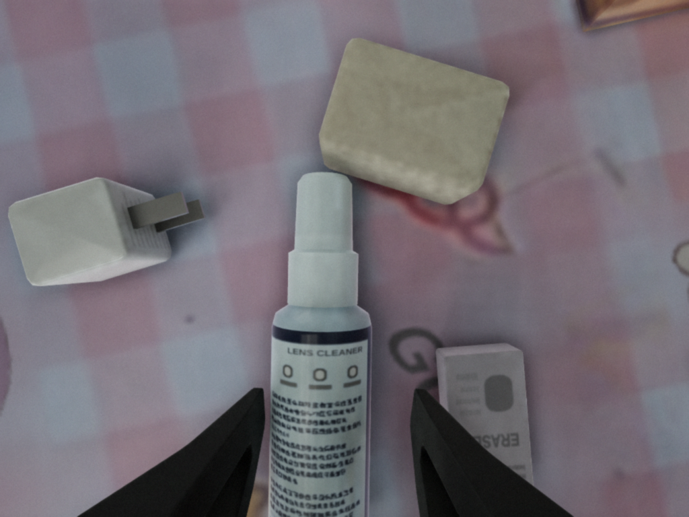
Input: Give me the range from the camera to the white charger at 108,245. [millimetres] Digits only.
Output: 98
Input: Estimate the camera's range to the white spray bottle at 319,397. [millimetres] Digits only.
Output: 95
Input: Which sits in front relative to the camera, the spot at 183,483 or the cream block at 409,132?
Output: spot at 183,483
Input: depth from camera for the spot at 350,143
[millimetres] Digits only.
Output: 99
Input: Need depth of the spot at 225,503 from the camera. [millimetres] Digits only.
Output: 88
